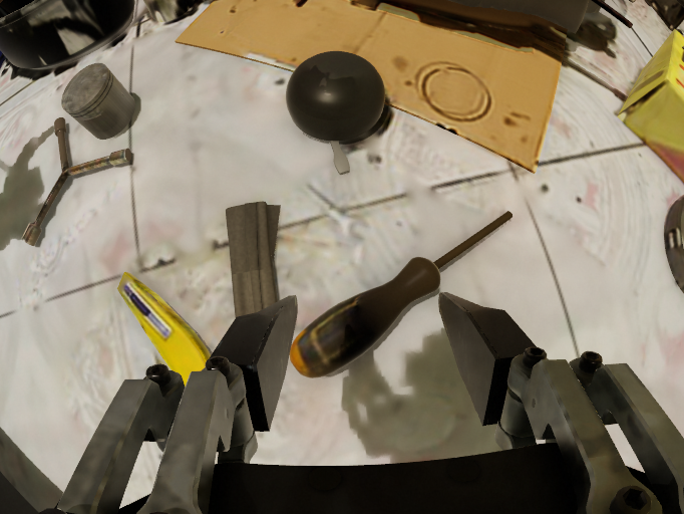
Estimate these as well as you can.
The yellow utility knife at (x=153, y=314) is at a depth of 243 mm.
The estimated depth of the grey piston at (x=93, y=97) from the camera is 244 mm.
The point at (x=518, y=428) appears at a camera distance of 69 mm.
